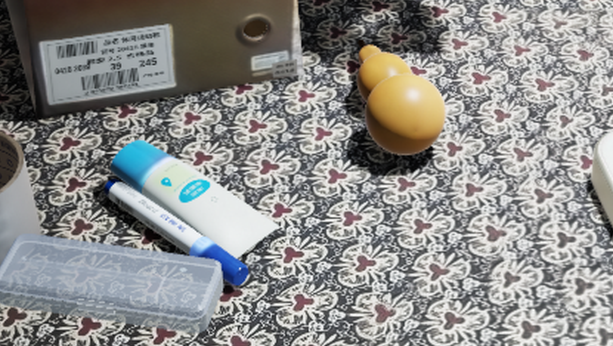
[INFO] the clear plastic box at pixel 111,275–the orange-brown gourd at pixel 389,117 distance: 22.5 centimeters
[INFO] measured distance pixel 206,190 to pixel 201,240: 4.8 centimeters
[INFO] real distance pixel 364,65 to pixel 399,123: 8.1 centimeters
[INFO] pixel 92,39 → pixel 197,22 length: 7.6 centimeters
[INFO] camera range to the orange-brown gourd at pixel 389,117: 106.3 centimeters
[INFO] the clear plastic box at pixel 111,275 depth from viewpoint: 98.3 centimeters
